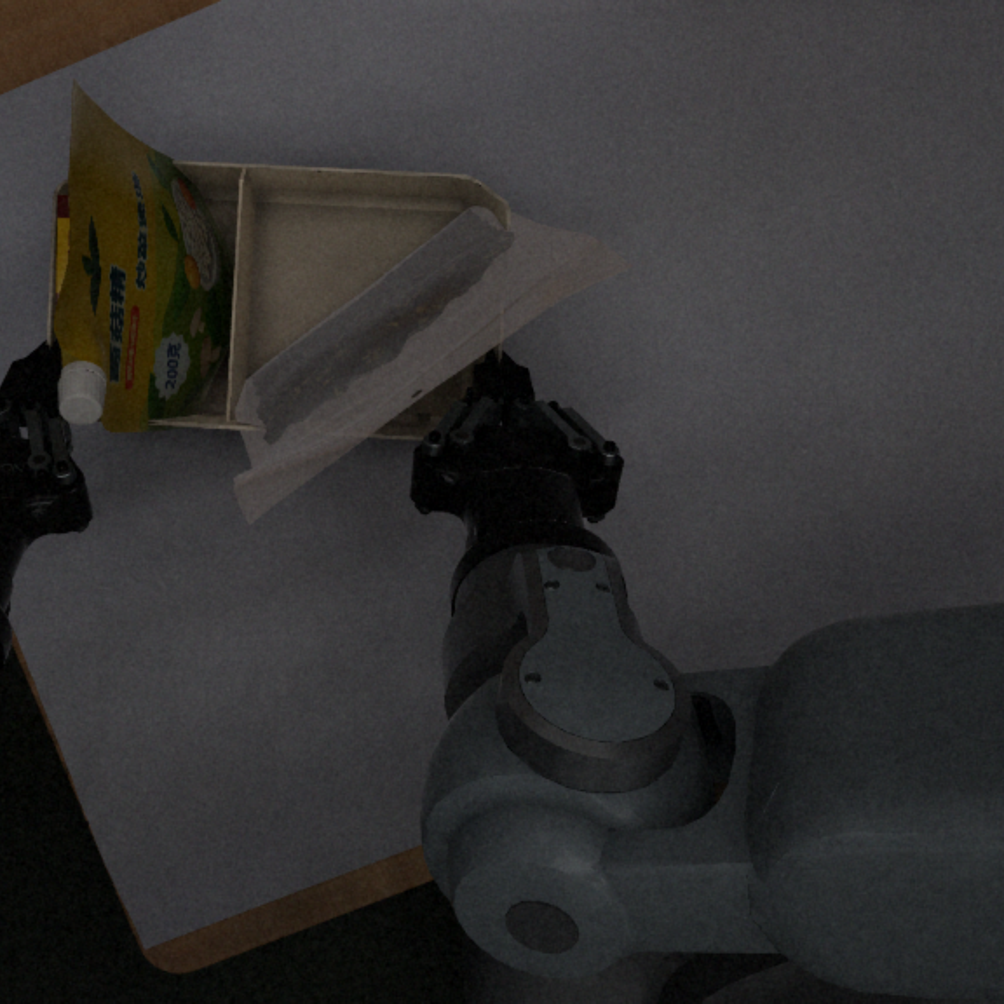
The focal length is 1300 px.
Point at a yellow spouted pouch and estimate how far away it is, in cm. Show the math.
Pixel: (176, 339)
Endpoints: (134, 431), (156, 149)
Size in the image = sqrt((156 - 134)**2 + (431 - 149)**2) = 283 px
Physical size ~ 14.9 cm
Depth = focal length * physical size / size in the image = 1300 * 14.9 / 283 = 68.4 cm
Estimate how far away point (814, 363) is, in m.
0.738
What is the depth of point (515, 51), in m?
0.735
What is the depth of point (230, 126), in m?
0.746
